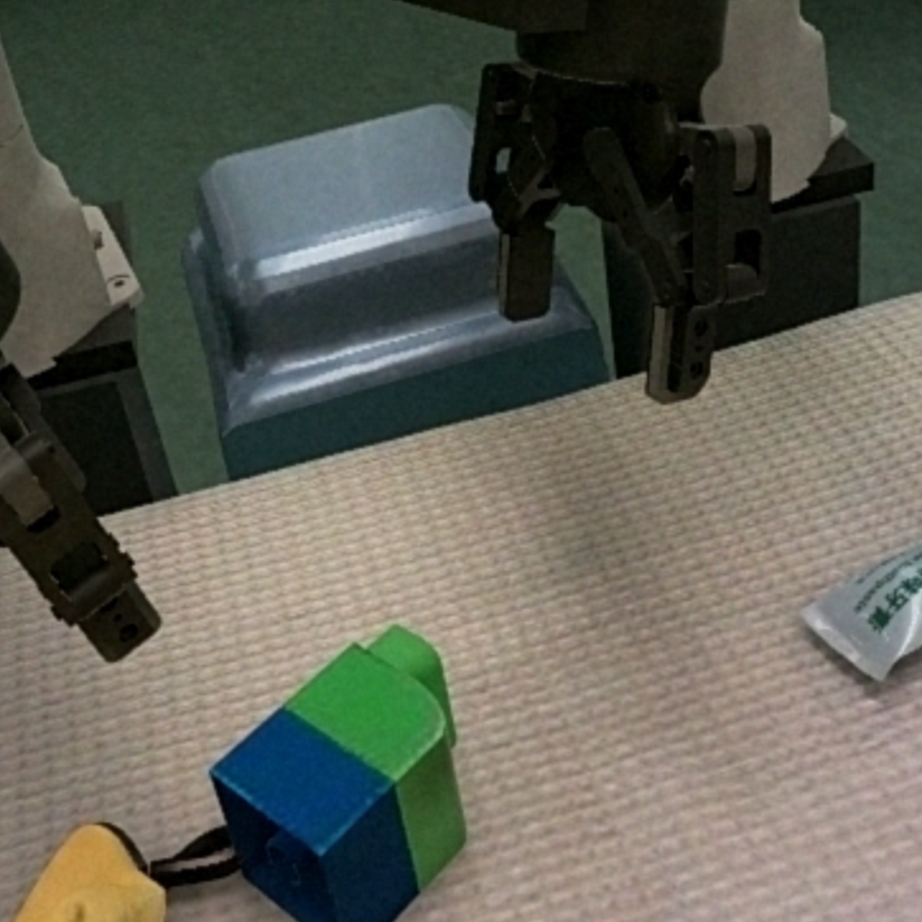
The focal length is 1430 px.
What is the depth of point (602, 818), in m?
0.570
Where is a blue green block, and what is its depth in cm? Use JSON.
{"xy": [347, 862], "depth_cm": 51.1}
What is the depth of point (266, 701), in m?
0.648
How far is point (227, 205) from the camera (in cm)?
101.9
